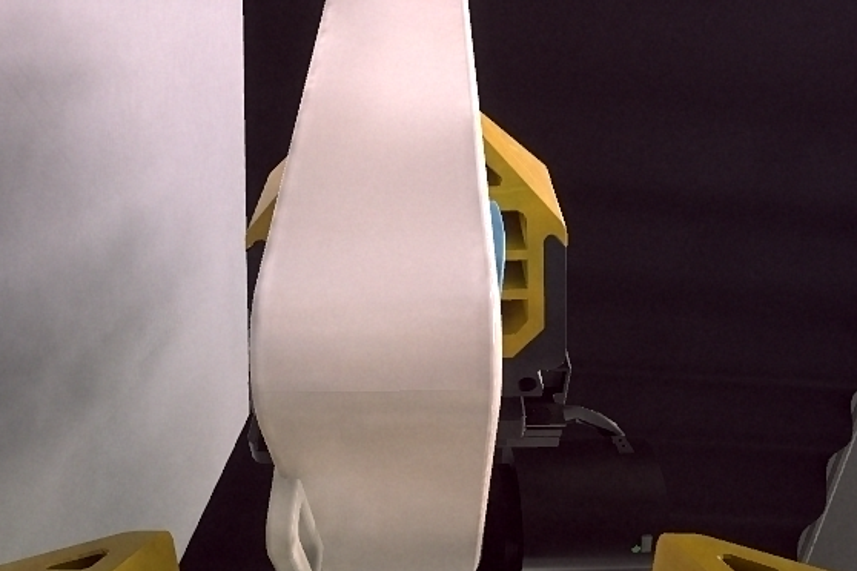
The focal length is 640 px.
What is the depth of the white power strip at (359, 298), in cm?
7.0
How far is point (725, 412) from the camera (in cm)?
154.2
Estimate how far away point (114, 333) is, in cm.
30.9
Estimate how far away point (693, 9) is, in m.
1.194
